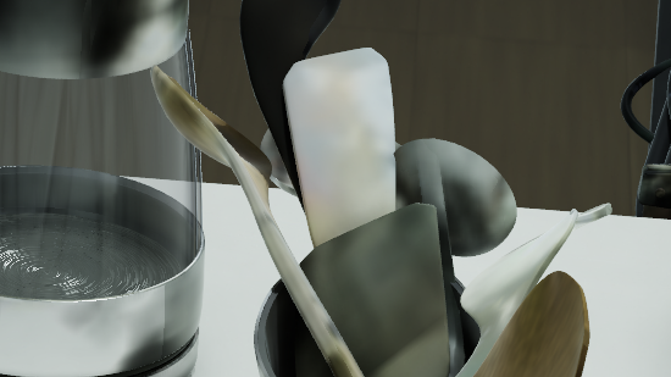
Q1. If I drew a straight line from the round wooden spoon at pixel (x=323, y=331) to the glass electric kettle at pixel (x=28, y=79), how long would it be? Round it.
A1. approx 0.2 m

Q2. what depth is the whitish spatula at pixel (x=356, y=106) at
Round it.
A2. I'd estimate 2.2 m.

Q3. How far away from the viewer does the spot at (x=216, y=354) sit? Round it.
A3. I'd say 2.4 m.

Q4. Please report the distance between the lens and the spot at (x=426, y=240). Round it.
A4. Roughly 2.2 m.

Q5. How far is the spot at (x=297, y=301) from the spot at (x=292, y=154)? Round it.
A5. approx 0.1 m

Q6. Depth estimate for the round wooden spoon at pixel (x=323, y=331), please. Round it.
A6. Approximately 2.2 m.

